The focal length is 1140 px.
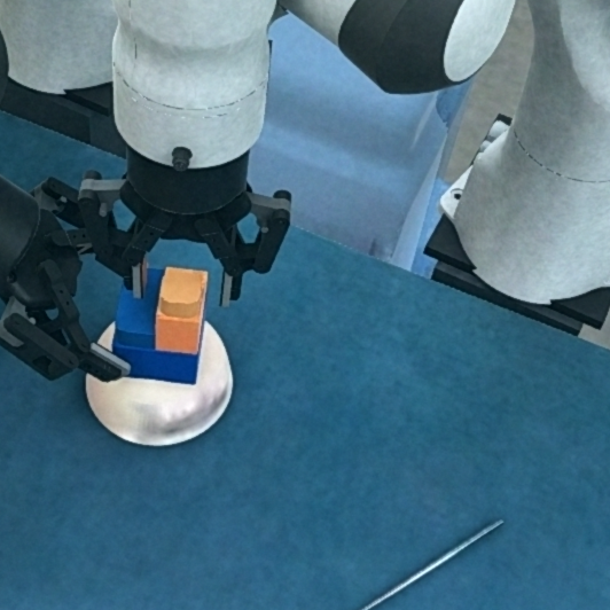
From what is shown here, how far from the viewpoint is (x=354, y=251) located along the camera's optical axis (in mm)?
1024

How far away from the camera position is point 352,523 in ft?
2.822

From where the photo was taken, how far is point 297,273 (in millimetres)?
1001

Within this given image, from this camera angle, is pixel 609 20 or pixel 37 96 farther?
pixel 37 96

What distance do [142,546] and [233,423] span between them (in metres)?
0.125

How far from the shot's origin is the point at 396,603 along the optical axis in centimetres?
82.5

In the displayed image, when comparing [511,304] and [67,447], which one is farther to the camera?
[511,304]

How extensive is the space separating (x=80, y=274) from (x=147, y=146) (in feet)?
1.155

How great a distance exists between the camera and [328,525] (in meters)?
0.857

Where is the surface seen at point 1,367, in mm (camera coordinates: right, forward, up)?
(-242, 907, -50)

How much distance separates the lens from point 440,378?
95.0 centimetres

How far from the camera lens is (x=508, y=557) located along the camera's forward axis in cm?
85.8

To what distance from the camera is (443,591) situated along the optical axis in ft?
2.742

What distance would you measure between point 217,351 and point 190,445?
0.076 metres

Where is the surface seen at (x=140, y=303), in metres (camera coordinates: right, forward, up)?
(-0.120, 0.826, 0.001)

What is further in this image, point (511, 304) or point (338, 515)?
point (511, 304)

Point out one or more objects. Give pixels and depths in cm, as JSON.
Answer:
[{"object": "bowl", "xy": [162, 413], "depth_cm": 85.7}, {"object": "thin silver stick", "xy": [443, 557], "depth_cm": 84.5}, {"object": "orange block", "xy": [180, 295], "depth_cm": 78.6}]

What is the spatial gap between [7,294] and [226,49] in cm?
27.4
